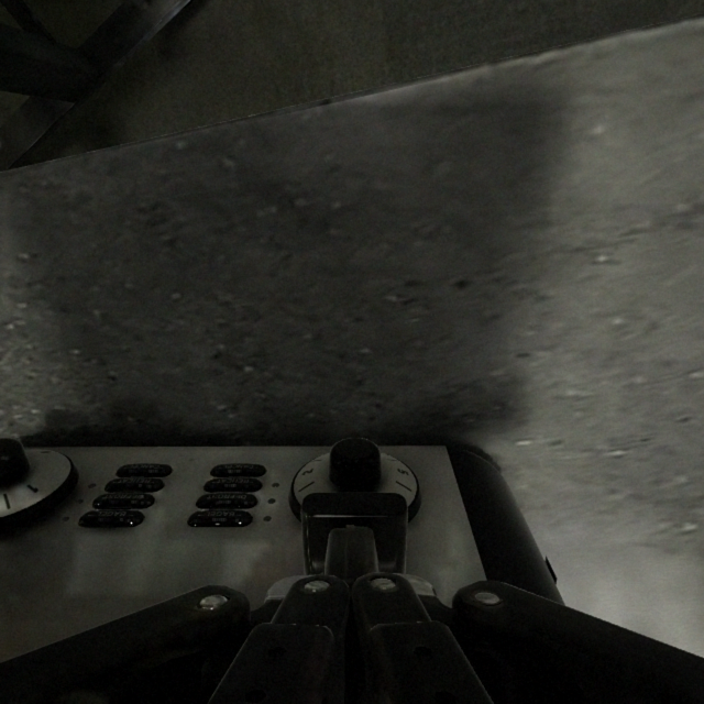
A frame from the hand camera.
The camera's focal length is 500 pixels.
Operator: So how far away from us is the surface at column 476, row 479 in this picture? I need it in cm. Digits only.
Robot: 20.8
Operator: Would you say the surface at column 700, row 356 or the surface at column 418, row 492 is farther from the camera?
Robot: surface at column 700, row 356
Operator: The surface at column 583, row 289 is how far from the camera? I need it in cm. Digits only.
Robot: 21.6
Operator: The surface at column 573, row 473 — depth? I need it in cm. Digits only.
Robot: 25.0
Operator: What's the depth of the surface at column 686, row 356 in this frame? I need it in cm. Digits only.
Robot: 22.7
Operator: The surface at column 583, row 289 and the surface at column 573, row 473: distance? I need it in cm. Digits only.
Robot: 9.5
Operator: I'd like the distance from the camera to the surface at column 88, row 227. I need it in cm. Digits only.
Robot: 20.9
